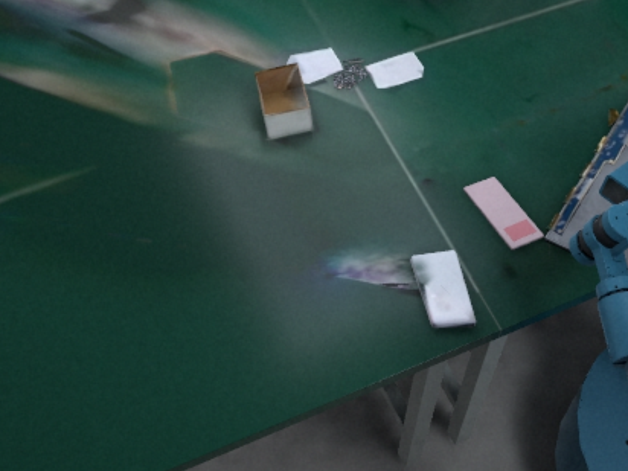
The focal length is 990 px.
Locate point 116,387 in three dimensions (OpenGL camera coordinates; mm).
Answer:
(-318, -245, -1603)

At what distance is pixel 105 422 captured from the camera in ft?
5.15

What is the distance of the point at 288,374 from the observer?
1616 millimetres

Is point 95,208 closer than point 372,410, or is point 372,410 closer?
point 95,208

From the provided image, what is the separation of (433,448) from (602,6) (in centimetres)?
105.6

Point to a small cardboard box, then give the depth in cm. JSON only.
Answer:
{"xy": [279, 110], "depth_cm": 190.5}

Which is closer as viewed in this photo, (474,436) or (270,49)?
(270,49)

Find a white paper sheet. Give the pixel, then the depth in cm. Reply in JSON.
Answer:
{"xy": [380, 72], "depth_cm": 195.7}

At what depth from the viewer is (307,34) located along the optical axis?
2014mm

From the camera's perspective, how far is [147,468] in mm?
1532

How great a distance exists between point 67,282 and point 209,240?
0.832 ft

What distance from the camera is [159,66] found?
196.8 cm

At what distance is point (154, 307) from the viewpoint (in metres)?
1.68

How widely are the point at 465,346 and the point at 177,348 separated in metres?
0.48

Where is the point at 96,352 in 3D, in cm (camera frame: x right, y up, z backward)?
(-35.7, -19.3, -163.6)

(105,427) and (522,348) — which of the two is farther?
(522,348)

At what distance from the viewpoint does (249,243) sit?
1.75 metres

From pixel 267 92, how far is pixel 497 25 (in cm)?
50.2

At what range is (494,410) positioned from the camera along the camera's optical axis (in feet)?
7.78

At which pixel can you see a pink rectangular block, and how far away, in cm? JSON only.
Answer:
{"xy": [493, 194], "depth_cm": 179.5}
